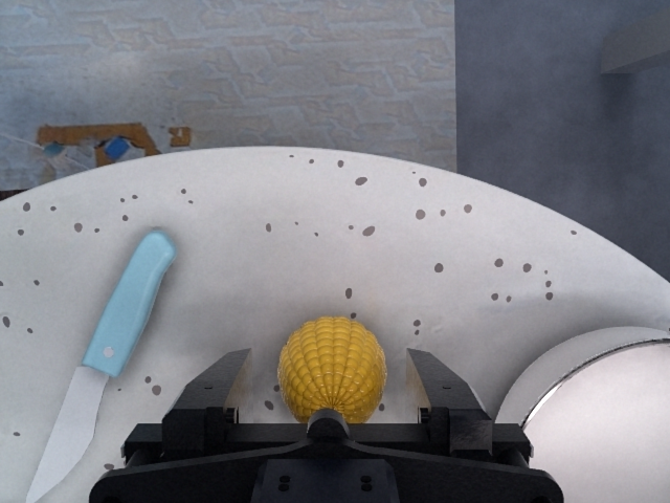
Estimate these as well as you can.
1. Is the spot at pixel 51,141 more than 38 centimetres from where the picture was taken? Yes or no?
Yes.
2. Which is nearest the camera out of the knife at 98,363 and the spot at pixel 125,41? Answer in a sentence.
That's the knife at 98,363.
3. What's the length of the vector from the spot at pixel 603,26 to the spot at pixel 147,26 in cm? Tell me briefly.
Just about 52.5 centimetres.
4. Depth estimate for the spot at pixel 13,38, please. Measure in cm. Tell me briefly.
Close to 68.1 centimetres.
